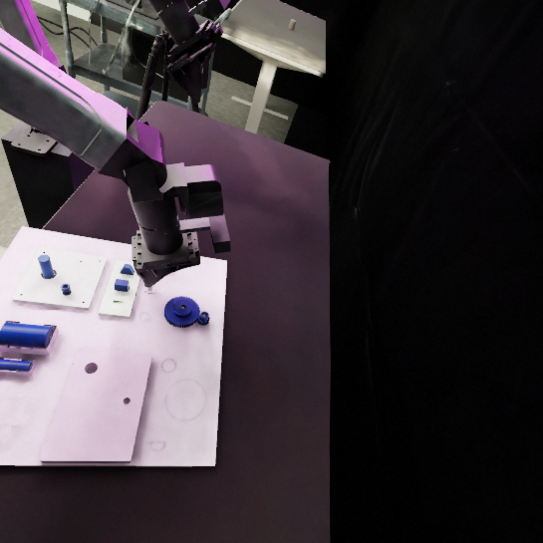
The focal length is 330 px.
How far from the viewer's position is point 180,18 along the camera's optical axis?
60.0 cm

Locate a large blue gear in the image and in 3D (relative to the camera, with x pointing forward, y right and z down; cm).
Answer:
[184, 316], at (58.7, -15.2, 7.8)

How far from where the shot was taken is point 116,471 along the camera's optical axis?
444mm

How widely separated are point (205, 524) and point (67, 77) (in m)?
0.543

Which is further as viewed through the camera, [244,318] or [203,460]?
[244,318]

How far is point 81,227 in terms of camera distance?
66.5cm

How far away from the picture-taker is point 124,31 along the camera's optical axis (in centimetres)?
149.9

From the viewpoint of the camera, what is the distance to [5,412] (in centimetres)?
44.2

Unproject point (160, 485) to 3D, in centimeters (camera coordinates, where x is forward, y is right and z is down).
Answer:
(44.9, -14.7, 28.4)

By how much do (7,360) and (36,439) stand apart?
0.121 meters

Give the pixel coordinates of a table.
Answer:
(304,53)

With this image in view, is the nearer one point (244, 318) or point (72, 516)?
point (72, 516)

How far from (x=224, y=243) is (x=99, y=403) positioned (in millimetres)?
283

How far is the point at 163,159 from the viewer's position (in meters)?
0.388

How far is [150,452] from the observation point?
1.519ft

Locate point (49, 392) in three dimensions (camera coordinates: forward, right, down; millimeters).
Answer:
(471, -310, 168)

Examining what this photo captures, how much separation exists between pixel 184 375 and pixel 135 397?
3.12 inches

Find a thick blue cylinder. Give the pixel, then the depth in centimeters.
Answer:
(27, 340), 47.7 centimeters

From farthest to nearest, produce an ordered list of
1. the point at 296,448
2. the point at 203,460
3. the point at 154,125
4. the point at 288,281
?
the point at 154,125, the point at 288,281, the point at 296,448, the point at 203,460

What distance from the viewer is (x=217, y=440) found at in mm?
502
